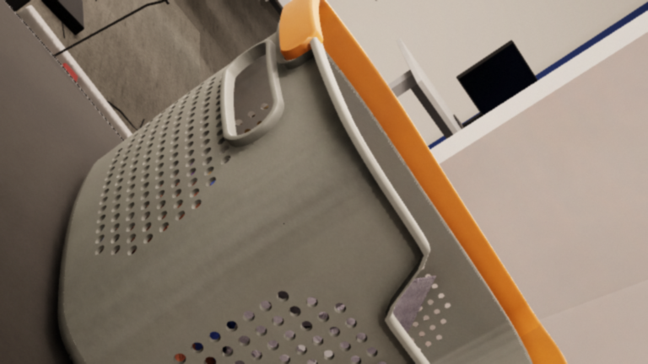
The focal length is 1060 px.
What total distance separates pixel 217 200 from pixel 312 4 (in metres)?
0.161

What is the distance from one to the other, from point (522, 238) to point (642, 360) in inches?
7.63

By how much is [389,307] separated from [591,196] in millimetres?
468

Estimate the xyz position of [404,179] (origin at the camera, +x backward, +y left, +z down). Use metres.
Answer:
(-0.784, -0.060, -0.002)

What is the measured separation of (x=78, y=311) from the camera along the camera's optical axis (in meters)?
0.549

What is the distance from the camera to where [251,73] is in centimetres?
72.4

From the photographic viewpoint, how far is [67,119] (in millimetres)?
761

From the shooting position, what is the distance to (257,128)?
21.59 inches

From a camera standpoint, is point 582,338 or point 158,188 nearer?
point 158,188

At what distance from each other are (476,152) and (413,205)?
13.7 cm

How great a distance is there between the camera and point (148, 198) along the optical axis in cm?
57.9

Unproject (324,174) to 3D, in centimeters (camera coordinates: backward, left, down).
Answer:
(-51.1, 0.0, -0.3)

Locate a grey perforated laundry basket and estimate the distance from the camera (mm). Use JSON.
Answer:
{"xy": [280, 196], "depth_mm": 517}

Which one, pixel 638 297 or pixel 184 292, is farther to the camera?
pixel 638 297

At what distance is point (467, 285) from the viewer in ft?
2.707

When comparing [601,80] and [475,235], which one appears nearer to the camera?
[475,235]

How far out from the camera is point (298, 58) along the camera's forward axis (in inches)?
22.95

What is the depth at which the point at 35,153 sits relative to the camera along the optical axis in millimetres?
678
